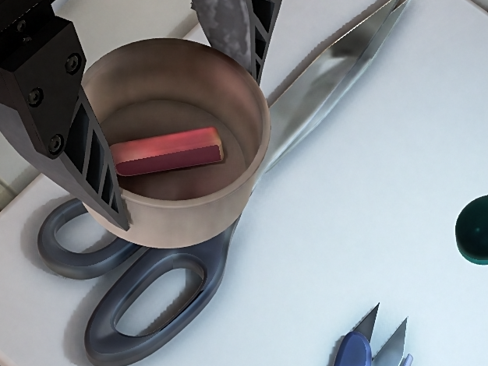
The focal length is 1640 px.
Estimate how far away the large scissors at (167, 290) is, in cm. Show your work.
Physical size ≈ 3.7 cm
Opposite edges: (136, 259), (195, 317)
Size in pixels = √((195 − 136)² + (317 − 259)²) = 83 px
Depth = focal length × physical size ÷ size in pixels = 1640 × 3.7 ÷ 83 = 73.1 cm
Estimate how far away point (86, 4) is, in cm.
83.2
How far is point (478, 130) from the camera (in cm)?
78.7
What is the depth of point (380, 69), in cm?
80.2
